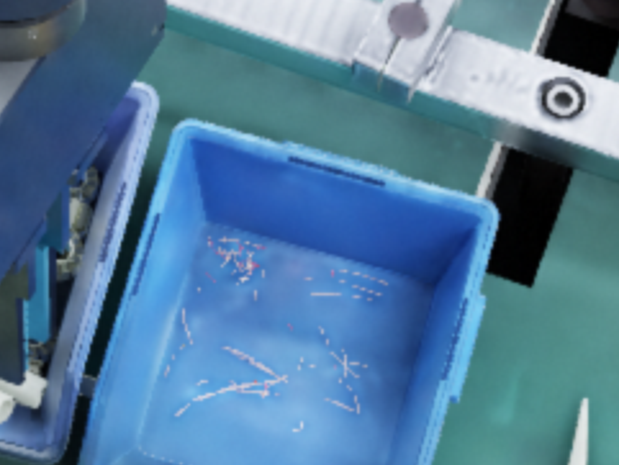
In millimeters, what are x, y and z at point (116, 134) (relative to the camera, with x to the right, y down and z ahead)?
(-71, -36, 1809)

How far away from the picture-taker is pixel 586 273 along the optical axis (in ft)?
6.011

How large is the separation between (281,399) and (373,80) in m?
0.123

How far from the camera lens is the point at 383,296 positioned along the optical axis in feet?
5.983

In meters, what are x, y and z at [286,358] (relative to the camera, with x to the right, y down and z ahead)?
(-0.009, 0.046, 1.815)

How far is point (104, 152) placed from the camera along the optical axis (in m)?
1.822

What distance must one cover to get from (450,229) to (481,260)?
0.083 feet

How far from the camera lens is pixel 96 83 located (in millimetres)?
1689

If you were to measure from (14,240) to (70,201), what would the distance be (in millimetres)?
156

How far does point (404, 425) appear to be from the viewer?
1794 mm

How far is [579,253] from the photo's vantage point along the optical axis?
1.835 m

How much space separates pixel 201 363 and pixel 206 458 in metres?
0.036

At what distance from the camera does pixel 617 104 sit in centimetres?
180.3

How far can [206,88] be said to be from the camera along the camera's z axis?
1.849 m

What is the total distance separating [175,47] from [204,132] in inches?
3.19

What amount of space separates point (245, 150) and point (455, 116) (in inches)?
3.36

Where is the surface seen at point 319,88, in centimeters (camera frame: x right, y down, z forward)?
(0.4, -5.4, 185.1)

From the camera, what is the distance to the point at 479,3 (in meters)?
1.864
